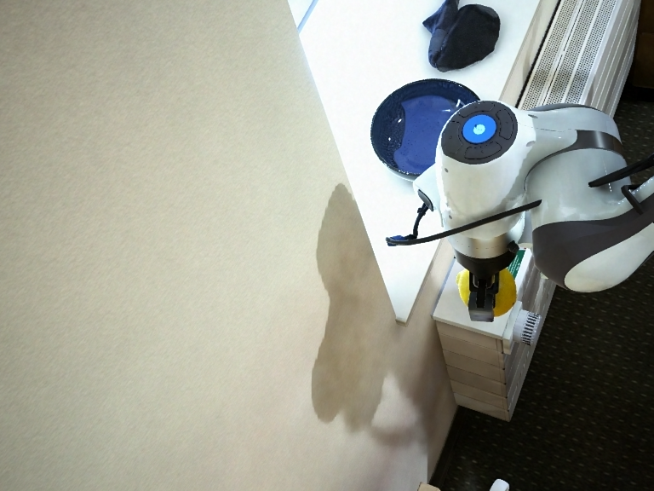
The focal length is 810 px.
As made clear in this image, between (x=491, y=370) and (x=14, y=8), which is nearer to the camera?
(x=14, y=8)

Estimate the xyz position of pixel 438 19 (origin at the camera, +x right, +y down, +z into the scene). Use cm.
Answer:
(19.8, -39.9, 143.6)

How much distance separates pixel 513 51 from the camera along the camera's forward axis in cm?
141.1

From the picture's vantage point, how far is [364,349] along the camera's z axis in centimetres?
110.9

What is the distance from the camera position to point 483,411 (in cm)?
170.6

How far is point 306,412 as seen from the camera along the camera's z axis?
0.970m

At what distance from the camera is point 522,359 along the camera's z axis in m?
1.635

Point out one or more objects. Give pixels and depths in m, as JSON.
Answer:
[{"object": "dark cloth", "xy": [477, 40], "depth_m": 1.409}]

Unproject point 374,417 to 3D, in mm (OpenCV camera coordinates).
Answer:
(71, 259, 1230)

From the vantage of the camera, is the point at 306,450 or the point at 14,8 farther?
the point at 306,450

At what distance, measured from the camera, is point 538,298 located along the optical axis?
5.339ft

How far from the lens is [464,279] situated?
1.025m

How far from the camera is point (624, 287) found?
1972mm

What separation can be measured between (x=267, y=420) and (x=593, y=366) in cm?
123.1

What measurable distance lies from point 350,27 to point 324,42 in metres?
0.056

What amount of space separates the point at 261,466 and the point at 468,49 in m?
0.841

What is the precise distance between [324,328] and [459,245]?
0.640ft

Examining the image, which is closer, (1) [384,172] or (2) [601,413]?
(1) [384,172]
